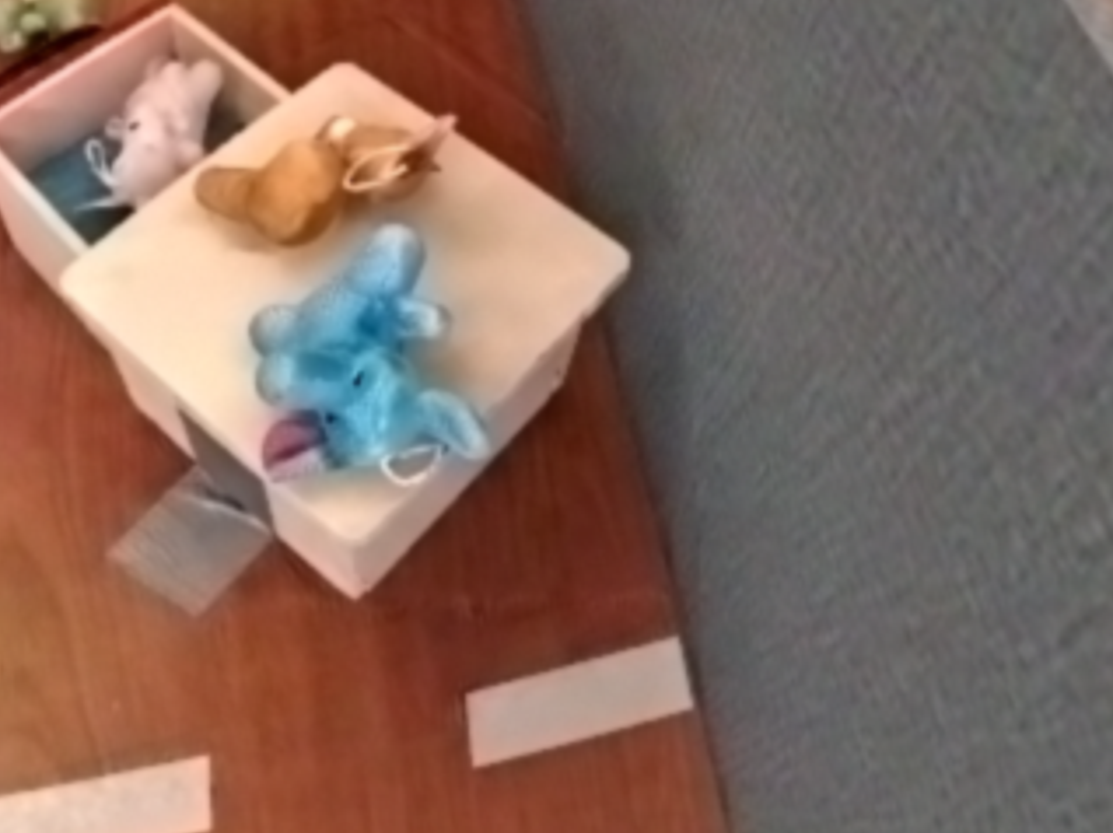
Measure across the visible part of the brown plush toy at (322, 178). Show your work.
Physical size ~ 8.3 cm
Endpoints: (228, 217), (451, 127)
Apparent size = sqrt((451 - 228)**2 + (217 - 127)**2) = 240 px
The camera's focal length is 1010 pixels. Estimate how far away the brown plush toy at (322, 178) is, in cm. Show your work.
Distance from the camera = focal length * physical size / apparent size = 1010 * 8.3 / 240 = 34.9 cm
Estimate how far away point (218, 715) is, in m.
0.37
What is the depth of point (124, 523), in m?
0.40
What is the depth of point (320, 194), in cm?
32.4
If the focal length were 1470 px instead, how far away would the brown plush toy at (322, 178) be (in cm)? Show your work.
Distance from the camera = focal length * physical size / apparent size = 1470 * 8.3 / 240 = 50.8 cm
